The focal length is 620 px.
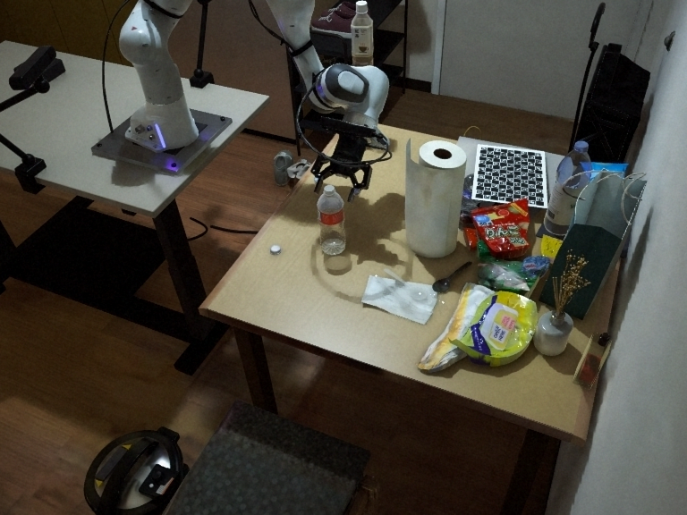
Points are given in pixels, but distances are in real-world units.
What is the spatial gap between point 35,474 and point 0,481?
109 mm

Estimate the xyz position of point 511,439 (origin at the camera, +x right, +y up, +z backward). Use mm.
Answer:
(554, -601, -2054)

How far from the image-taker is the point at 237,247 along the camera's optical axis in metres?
2.76

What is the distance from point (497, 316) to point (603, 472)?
1.476 feet

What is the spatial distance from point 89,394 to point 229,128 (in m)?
1.10

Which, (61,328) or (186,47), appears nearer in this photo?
(61,328)

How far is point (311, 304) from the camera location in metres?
1.50

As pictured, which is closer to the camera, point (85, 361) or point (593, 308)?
point (593, 308)

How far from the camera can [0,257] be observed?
2550 millimetres

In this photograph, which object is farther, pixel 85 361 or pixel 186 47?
pixel 186 47

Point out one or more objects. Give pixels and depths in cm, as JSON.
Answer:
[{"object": "white vase", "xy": [551, 331], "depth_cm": 131.5}, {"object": "red snack bag", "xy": [499, 223], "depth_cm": 158.9}, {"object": "clear plastic bottle", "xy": [333, 240], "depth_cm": 157.3}, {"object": "white paper towel roll", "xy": [427, 182], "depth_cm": 143.7}, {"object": "folded wagon", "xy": [610, 140], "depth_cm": 218.7}]

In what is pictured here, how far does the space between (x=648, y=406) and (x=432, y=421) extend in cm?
135.5

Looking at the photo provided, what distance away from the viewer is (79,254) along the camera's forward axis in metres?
2.49

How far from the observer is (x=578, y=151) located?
1468 mm

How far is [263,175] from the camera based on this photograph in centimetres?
312.6

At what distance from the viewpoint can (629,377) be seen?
1022mm

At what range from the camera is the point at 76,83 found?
2.19 m

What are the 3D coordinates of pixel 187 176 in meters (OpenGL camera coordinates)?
(-0.444, 0.230, -1.777)
